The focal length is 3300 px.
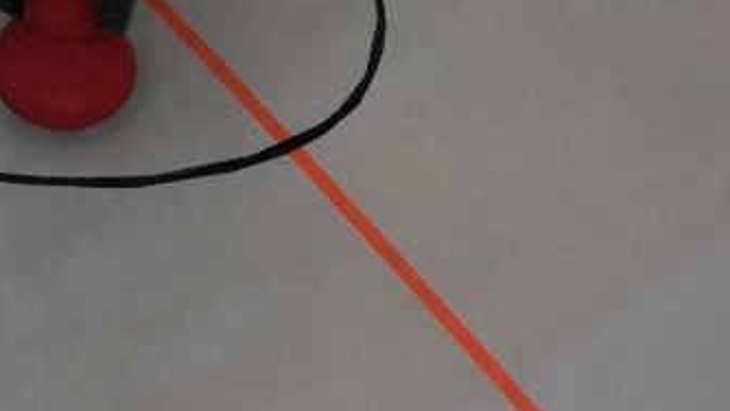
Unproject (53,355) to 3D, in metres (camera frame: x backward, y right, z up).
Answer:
(-0.983, -0.093, -0.045)

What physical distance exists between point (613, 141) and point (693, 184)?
2.9cm

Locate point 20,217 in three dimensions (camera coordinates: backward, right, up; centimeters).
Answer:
(-100.7, -10.5, -0.4)

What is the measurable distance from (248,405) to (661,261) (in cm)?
14.6

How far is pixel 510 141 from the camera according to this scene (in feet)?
3.461

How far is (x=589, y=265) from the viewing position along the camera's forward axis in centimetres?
103.4

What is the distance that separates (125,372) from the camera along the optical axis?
98.4cm

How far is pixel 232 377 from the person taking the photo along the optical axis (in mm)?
990

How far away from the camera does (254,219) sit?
3.351ft

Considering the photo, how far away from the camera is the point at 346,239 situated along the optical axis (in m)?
1.024

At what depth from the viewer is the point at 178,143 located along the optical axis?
3.385 ft

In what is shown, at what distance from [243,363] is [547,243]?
10.9 cm

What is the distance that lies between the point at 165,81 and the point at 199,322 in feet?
0.290

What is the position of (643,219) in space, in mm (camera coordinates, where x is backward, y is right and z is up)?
(-1047, 88, -5)

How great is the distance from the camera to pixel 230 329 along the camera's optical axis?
999 millimetres

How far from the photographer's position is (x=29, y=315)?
989 mm
